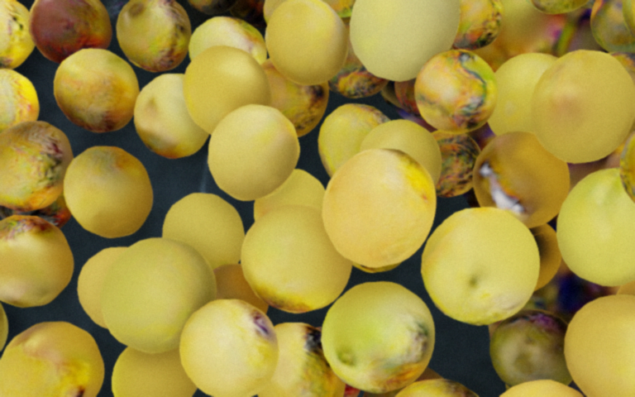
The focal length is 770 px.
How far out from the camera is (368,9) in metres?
0.259

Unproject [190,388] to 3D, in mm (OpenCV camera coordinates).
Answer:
(-41, 62, 251)

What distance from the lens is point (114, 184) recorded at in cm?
26.6

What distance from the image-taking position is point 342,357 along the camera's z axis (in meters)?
0.220

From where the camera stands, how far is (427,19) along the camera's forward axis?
0.830 ft

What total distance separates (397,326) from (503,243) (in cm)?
3.7

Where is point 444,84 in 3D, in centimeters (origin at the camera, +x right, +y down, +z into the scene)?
(4.0, -3.6, 24.6)

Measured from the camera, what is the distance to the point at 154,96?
0.280 meters

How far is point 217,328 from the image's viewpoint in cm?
22.1

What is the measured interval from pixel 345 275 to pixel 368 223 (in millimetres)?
34

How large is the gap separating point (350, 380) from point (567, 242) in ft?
0.238

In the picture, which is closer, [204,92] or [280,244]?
[280,244]

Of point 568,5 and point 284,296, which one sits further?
point 568,5

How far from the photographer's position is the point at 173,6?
0.991 ft

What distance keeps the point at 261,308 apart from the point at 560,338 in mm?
96

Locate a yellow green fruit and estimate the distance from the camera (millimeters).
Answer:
(178, 279), 232 millimeters

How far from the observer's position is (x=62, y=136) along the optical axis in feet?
0.931

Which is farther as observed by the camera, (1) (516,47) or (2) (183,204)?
(1) (516,47)
